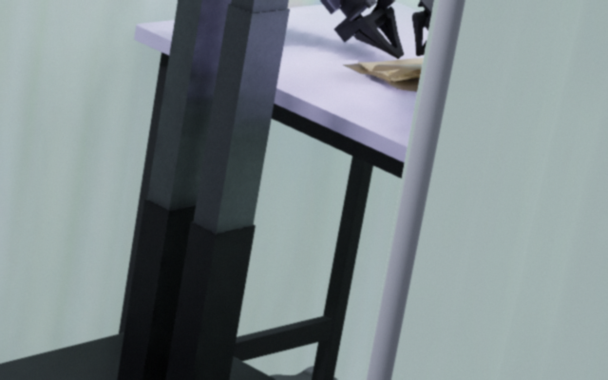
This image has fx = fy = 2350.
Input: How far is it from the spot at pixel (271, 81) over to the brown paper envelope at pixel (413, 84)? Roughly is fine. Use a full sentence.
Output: The 3D distance between the spot at pixel (271, 81) and the brown paper envelope at pixel (413, 84) comes to 0.4 meters.
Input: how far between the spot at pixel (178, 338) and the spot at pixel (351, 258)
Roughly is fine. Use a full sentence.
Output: In the real scene, the spot at pixel (178, 338) and the spot at pixel (351, 258) are separated by 0.9 meters, point to point.
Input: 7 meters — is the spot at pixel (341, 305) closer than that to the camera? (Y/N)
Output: Y.
